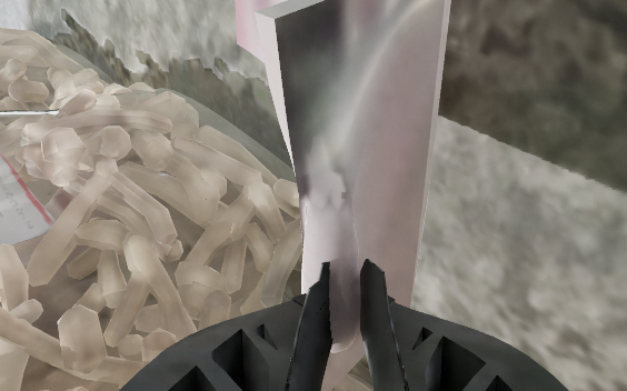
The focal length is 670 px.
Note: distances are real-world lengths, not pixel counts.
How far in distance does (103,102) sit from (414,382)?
0.314 metres

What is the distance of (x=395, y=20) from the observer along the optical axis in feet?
0.407

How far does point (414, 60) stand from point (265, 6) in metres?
0.178

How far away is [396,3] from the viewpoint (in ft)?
0.402

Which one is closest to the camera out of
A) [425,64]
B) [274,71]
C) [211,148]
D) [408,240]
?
[274,71]

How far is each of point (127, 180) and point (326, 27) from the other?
8.85 inches

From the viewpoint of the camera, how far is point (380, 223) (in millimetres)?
146

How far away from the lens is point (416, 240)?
0.174 metres

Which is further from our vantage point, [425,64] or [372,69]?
[425,64]

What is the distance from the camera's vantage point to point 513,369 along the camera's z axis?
80mm

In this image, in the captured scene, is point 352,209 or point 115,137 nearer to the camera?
point 352,209

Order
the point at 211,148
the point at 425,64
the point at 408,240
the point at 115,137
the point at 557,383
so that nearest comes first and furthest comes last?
the point at 557,383 < the point at 425,64 < the point at 408,240 < the point at 115,137 < the point at 211,148

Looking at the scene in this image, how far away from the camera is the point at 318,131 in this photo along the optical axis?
0.113 m

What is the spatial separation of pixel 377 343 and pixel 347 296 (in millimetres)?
11

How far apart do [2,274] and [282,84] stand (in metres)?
0.222

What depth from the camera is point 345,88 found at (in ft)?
0.375

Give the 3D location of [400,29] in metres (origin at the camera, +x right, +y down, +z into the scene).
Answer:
(0.017, -0.032, 0.127)

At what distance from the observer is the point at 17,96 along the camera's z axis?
433mm

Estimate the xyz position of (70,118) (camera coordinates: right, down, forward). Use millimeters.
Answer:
(-119, -38, 327)

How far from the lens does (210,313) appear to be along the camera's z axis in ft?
1.036

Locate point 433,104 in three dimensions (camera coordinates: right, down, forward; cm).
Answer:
(2.7, -2.1, 15.2)

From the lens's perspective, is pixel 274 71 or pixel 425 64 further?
pixel 425 64
